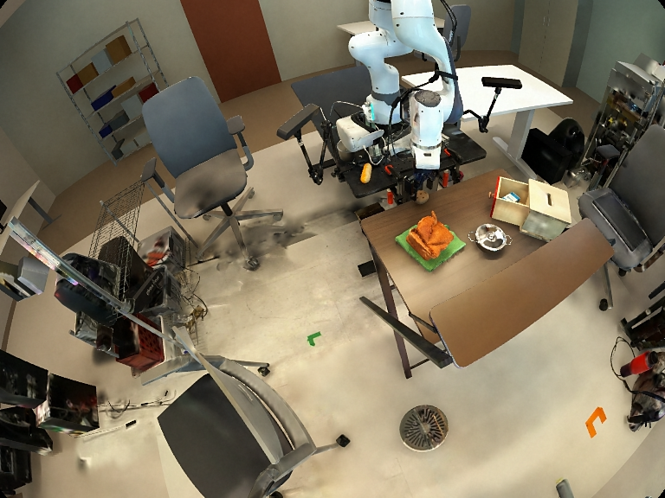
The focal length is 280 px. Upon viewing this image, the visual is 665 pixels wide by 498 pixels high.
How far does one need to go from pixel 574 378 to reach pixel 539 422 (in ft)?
1.05

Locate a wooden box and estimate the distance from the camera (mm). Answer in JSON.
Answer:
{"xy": [535, 213], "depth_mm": 694}

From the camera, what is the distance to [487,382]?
1.13 metres

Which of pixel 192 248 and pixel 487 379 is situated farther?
pixel 192 248

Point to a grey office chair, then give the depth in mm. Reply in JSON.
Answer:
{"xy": [642, 199], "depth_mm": 863}

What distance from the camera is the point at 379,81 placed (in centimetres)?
93.8

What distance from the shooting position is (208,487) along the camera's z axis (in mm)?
660

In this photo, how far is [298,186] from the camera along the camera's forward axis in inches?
83.72

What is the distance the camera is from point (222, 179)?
148.3 centimetres

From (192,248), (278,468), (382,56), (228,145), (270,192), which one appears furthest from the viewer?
(270,192)

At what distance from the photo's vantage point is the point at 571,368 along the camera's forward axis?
3.375 feet

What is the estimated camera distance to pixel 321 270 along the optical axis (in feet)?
5.44

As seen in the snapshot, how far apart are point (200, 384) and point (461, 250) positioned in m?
1.03

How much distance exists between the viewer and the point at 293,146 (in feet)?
8.11

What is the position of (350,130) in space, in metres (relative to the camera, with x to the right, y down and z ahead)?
(0.063, -0.423, 0.944)

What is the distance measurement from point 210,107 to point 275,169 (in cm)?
94.4

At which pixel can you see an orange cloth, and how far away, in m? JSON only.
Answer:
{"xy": [425, 245], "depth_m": 0.739}

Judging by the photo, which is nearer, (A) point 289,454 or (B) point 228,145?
(A) point 289,454

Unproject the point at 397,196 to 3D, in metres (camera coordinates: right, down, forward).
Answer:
(0.237, -0.190, 0.994)

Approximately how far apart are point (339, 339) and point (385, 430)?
0.52 meters

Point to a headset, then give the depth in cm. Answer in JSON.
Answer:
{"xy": [345, 126], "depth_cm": 95.8}
